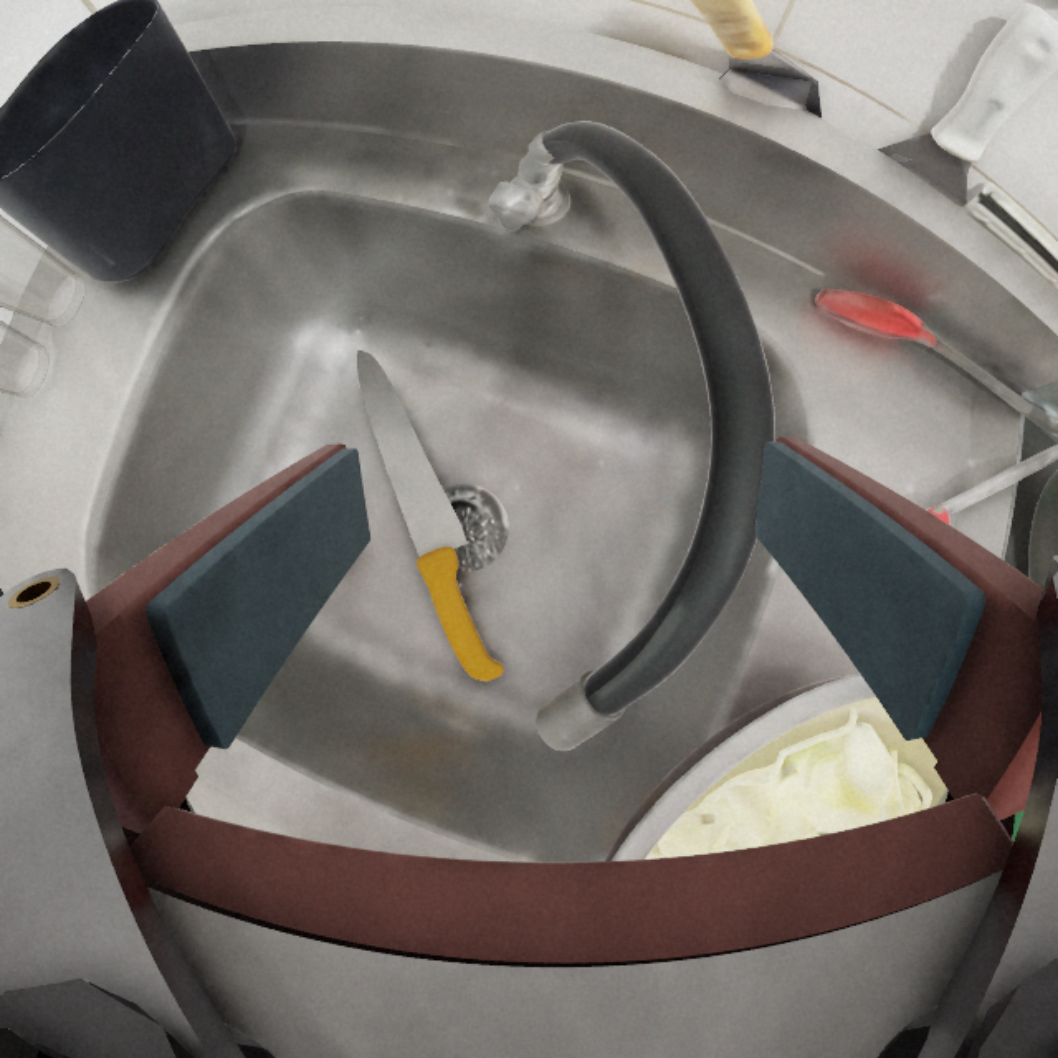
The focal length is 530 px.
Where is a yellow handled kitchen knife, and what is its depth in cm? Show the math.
Pixel: (379, 395)
Opposite edges: (405, 521), (452, 506)
Apparent size = √((452 − 405)² + (521 − 506)²) = 49 px
Physical size ≈ 5.3 cm
Distance = focal length × physical size / apparent size = 530 × 5.3 / 49 = 57.3 cm
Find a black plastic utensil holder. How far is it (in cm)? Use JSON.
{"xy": [76, 154], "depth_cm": 19.7}
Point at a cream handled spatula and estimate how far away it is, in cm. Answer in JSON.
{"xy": [754, 52], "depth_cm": 17.6}
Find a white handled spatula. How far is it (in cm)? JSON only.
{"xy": [926, 154], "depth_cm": 20.4}
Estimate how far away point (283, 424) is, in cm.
55.0
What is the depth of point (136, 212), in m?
0.29
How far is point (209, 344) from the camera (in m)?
0.39
